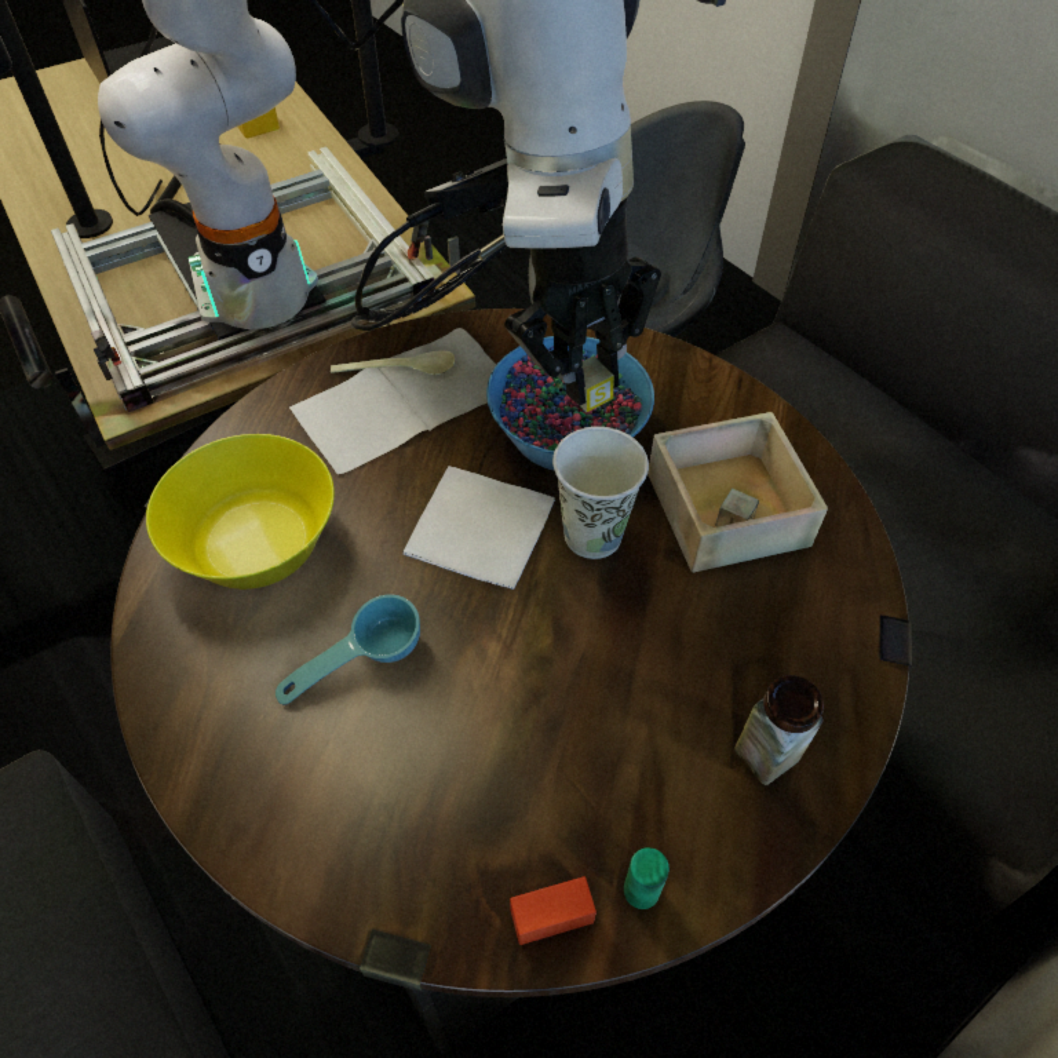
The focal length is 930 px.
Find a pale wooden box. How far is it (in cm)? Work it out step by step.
Location: (791, 500)
Endpoints: (662, 505), (808, 474)
Span in the image = sqrt((808 - 662)**2 + (505 - 474)**2) = 149 px
True span ~ 14.6 cm
Distance = focal length * true span / span in the image = 930 * 14.6 / 149 = 91.1 cm
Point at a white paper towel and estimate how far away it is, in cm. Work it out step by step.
Location: (371, 401)
Endpoints: (312, 442), (486, 355)
Span in the image = sqrt((486 - 312)**2 + (442 - 355)**2) = 195 px
True span ~ 23.0 cm
Distance = focal length * true span / span in the image = 930 * 23.0 / 195 = 109.7 cm
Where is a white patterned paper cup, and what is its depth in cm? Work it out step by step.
Location: (587, 462)
Endpoints: (594, 427), (614, 550)
Span in the image = sqrt((614 - 594)**2 + (550 - 427)**2) = 125 px
True span ~ 12.7 cm
Distance = focal length * true span / span in the image = 930 * 12.7 / 125 = 94.5 cm
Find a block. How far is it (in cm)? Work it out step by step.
Location: (597, 390)
Endpoints: (596, 406), (598, 360)
Span in the image = sqrt((598 - 596)**2 + (406 - 360)**2) = 46 px
True span ~ 3.8 cm
Distance = focal length * true span / span in the image = 930 * 3.8 / 46 = 76.8 cm
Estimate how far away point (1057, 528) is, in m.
1.76
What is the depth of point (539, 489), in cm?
98.3
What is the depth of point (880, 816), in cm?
161.2
